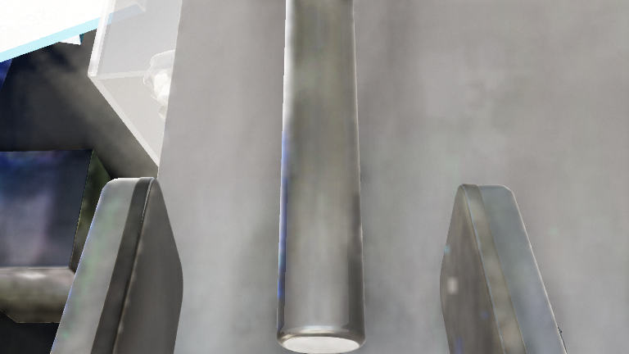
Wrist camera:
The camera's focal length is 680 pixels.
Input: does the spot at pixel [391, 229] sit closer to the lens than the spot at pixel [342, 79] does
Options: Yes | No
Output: No
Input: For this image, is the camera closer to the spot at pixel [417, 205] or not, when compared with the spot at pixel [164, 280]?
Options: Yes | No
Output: No
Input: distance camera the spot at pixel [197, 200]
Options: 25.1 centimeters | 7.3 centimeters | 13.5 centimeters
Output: 13.5 centimeters
